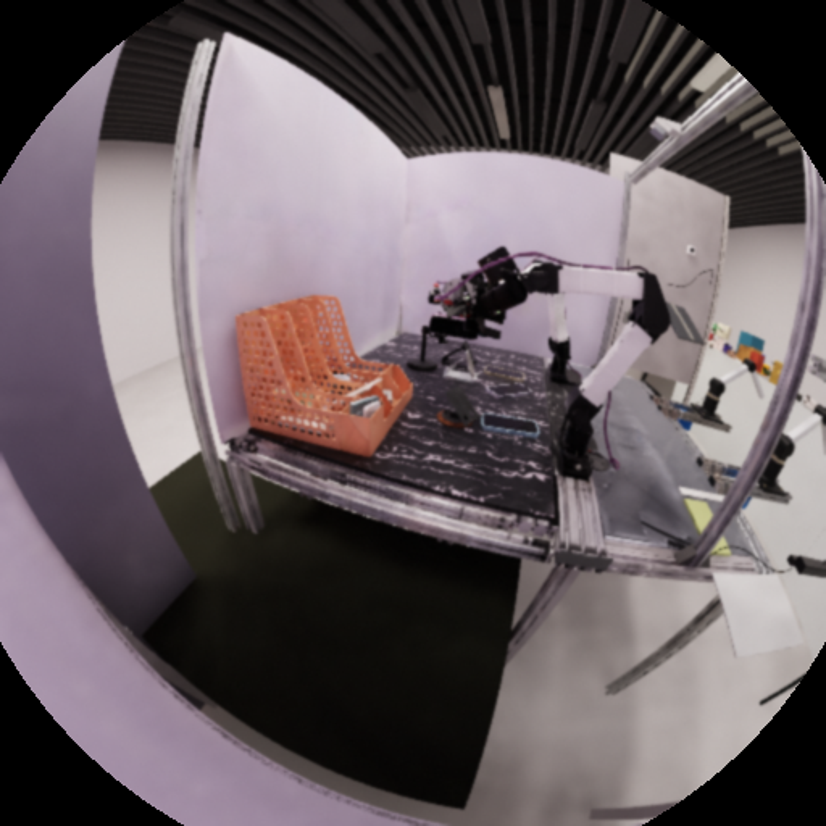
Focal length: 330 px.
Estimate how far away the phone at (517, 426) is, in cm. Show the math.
Physical span ≈ 15.4 cm
Opposite edges: (480, 420), (538, 430)
Span in the image = √((538 − 480)² + (430 − 420)²) = 59 px
Distance from the camera = focal length × physical span ÷ span in the image = 330 × 15.4 ÷ 59 = 86.1 cm
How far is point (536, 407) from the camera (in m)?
0.944
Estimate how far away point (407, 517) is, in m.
0.566
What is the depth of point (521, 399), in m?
0.989
